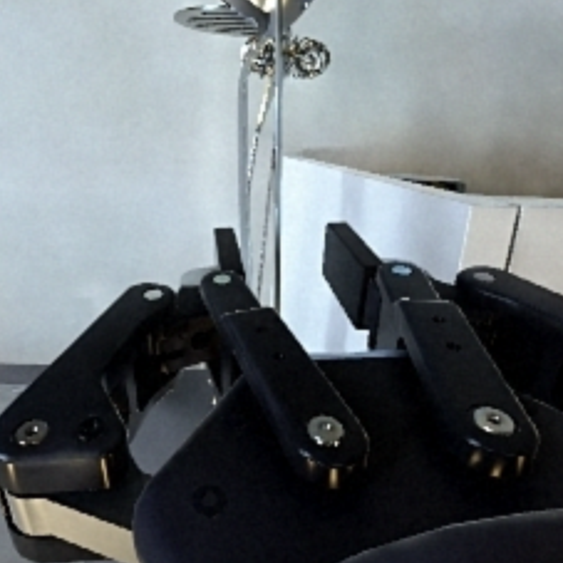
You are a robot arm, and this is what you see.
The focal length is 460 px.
How distant is the point at (x=373, y=378) from the point at (x=333, y=415)? Use inches. 0.8 inches
Work out how far the point at (x=8, y=554) is from the camera's viewpoint. Use inches. 11.4 inches
Please report the distance between the lens and the point at (x=373, y=378). Use inches. 3.8 inches
I'd like the distance from the camera to the point at (x=112, y=546). Use inches. 2.8 inches
Give me the depth of the point at (x=244, y=95). Use inches. 8.8 inches
How far is the point at (x=112, y=437) from where the picture was taken? Use inches. 2.8 inches
